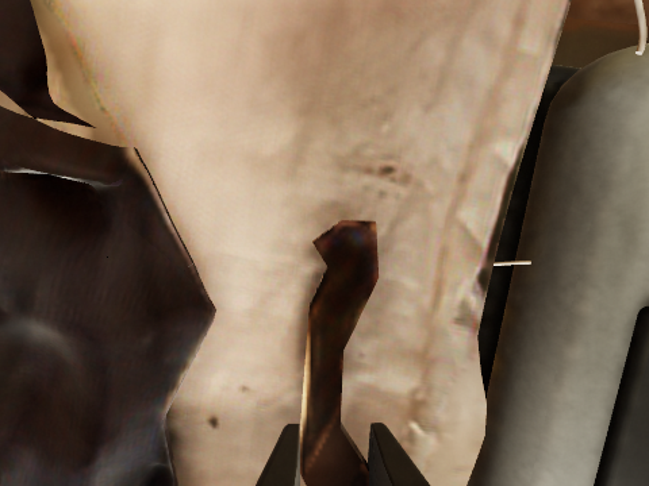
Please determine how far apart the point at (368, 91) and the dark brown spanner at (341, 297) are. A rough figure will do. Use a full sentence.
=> As the crow flies, the point at (368, 91) to the dark brown spanner at (341, 297) is 5 cm.
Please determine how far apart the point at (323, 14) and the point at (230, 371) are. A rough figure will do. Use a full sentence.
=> As the crow flies, the point at (323, 14) to the point at (230, 371) is 9 cm.
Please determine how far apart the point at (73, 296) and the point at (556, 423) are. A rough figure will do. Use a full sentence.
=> As the crow flies, the point at (73, 296) to the point at (556, 423) is 25 cm.
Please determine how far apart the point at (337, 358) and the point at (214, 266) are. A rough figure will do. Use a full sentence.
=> As the crow flies, the point at (337, 358) to the point at (214, 266) is 4 cm.
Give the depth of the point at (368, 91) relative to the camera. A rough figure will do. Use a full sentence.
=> The point at (368, 91) has a depth from the camera of 10 cm.
